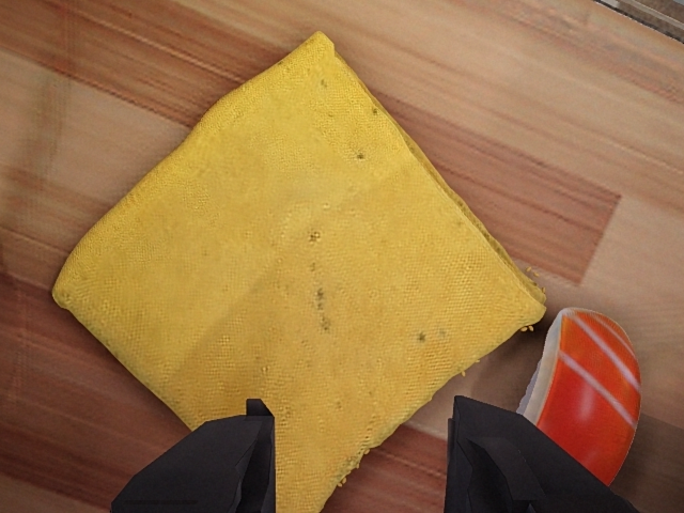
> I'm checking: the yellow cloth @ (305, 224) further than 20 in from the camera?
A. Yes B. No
B. No
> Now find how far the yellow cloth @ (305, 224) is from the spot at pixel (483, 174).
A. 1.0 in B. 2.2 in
B. 2.2 in
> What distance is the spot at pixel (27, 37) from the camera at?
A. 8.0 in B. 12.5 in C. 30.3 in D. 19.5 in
A. 8.0 in
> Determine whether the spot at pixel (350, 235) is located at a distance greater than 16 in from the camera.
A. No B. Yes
A. No
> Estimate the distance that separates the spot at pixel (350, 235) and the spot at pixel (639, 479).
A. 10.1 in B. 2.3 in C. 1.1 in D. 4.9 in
D. 4.9 in
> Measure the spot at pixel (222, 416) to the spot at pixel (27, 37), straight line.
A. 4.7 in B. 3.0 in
A. 4.7 in
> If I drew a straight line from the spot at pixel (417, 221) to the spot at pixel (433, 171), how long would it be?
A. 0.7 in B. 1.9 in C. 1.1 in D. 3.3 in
A. 0.7 in
